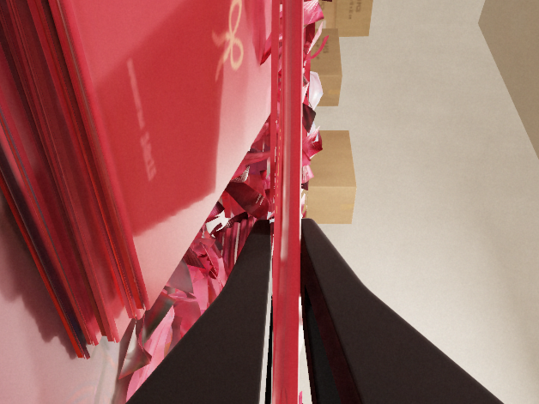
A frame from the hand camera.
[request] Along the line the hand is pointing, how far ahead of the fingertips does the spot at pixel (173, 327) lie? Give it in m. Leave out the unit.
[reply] 0.118
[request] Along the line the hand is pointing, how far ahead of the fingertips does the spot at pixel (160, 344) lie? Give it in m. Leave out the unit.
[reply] 0.083
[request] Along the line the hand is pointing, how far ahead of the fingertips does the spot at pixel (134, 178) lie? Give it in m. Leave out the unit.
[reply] 0.037
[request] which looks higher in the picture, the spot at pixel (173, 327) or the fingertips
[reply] The fingertips.
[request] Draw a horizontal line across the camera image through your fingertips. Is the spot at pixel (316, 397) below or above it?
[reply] Below.
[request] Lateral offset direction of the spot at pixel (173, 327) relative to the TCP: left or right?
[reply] left
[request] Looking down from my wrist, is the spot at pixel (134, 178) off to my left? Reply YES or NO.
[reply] YES.
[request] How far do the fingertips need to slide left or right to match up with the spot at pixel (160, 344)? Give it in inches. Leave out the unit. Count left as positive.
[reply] 2.2
